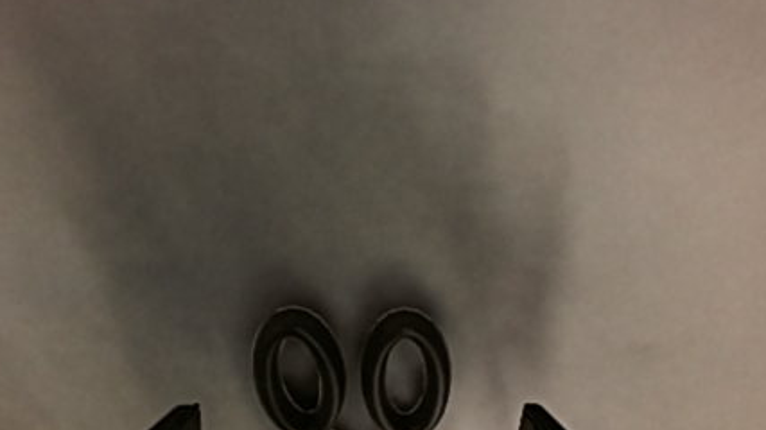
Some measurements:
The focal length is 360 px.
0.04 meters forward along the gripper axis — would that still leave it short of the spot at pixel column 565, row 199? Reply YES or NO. NO
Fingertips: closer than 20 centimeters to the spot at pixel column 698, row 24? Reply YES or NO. YES
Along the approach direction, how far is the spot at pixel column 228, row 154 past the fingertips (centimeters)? 2.3 centimeters
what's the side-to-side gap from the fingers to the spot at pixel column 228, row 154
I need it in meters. 0.036 meters to the left
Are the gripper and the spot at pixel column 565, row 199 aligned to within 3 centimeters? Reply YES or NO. NO
